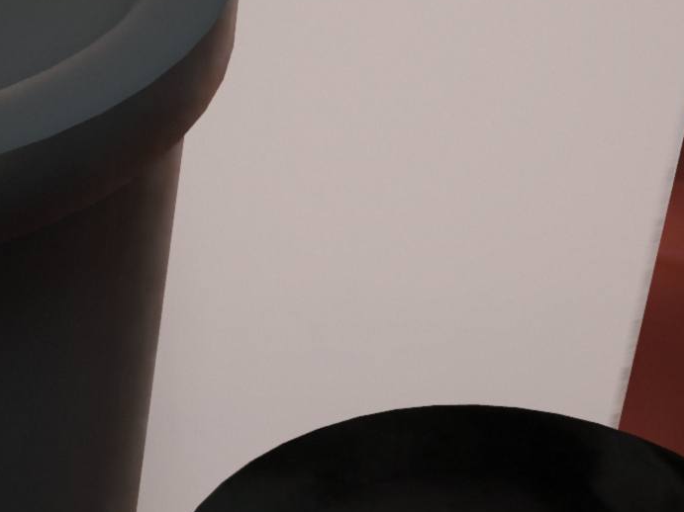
- lens-to-spot at 201,313 distance (millimeters): 1100
- Distance (the spot at 457,398, the spot at 131,66) (millimeters): 430
- the spot at 525,65-the spot at 92,305 closer to camera: spot at 92,305
- dist the spot at 92,305 to the spot at 165,341 (millimeters): 310
- the spot at 171,372 observed depth (millimeters): 1118
